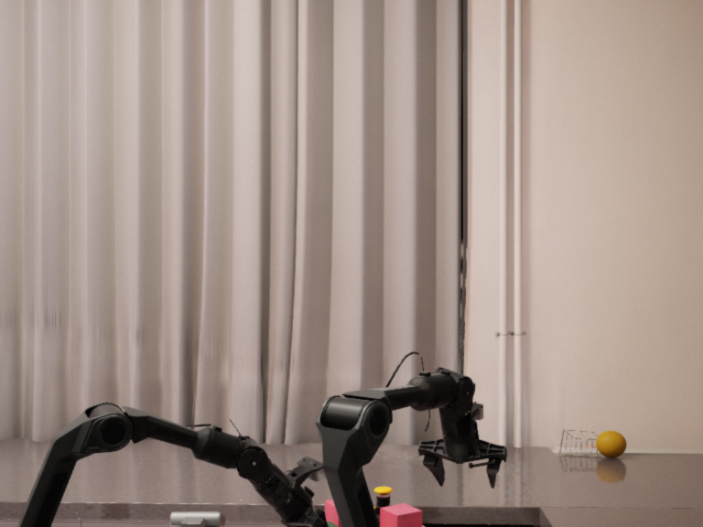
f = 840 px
Operator: Please estimate how far the surface at [231, 488] lies from the yellow melon seen at [610, 446]. Measure in m. Answer in JSON.
Robot: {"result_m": 1.04}
Operator: Range to the yellow melon seen at [610, 446] (m)? Answer in JSON.
Robot: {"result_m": 2.32}
Operator: Estimate depth: the surface at [459, 434]. Measure in m. Answer in JSON.
Robot: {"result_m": 1.47}
Operator: How far away does the surface at [106, 510] sit from the point where this was shot (m)? Answer in JSON.
Robot: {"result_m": 1.92}
Operator: Checking: how far is the surface at [459, 434] from the surface at [88, 482] (m)? Answer in JSON.
Robot: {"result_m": 1.07}
Operator: Does the surface at [594, 484] lie beyond 1.1 metres of the camera? Answer in JSON.
Robot: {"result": true}
Operator: Does the surface at [697, 526] appear closer to the camera than the surface at [88, 482] in this picture? Answer in JSON.
Robot: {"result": true}
Operator: I'd like the distance from the camera to the surface at [231, 488]. Measure in m. Answer in JSON.
Robot: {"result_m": 2.04}
